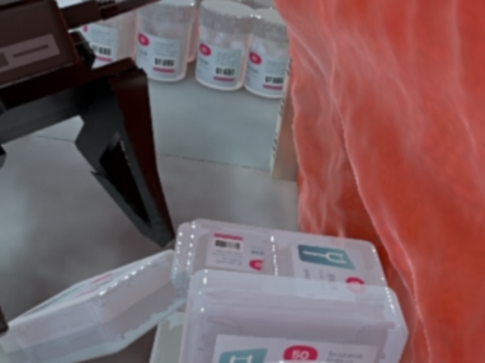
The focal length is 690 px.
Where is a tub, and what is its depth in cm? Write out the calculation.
Location: (212, 56)
Endpoints: (216, 88), (225, 34)
Size in pixels = sqrt((225 - 216)^2 + (88 - 34)^2) = 55 px
Actual size: about 5.4 cm
Depth = focal length * actual size / size in pixels = 690 * 5.4 / 55 = 67.7 cm
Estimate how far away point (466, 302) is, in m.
0.20
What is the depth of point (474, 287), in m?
0.20
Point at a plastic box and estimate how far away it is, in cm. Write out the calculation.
Location: (47, 329)
Endpoints: (10, 361), (186, 273)
Size in pixels = sqrt((186 - 10)^2 + (361 - 273)^2) = 197 px
Actual size: about 9.2 cm
Depth = focal length * actual size / size in pixels = 690 * 9.2 / 197 = 32.2 cm
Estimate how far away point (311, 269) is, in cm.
32.6
